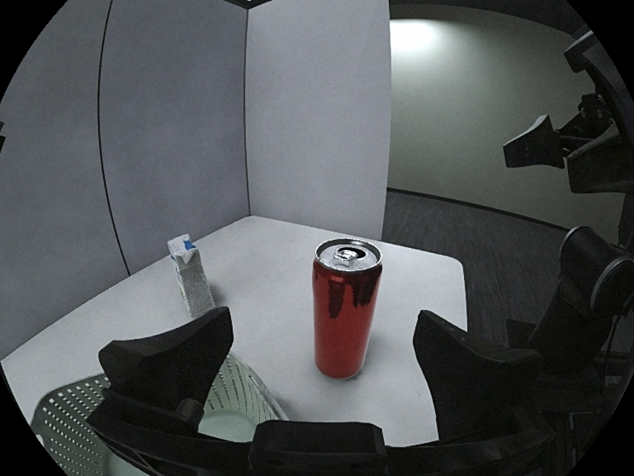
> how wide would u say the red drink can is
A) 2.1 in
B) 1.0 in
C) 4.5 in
A
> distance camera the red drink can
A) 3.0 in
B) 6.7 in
B
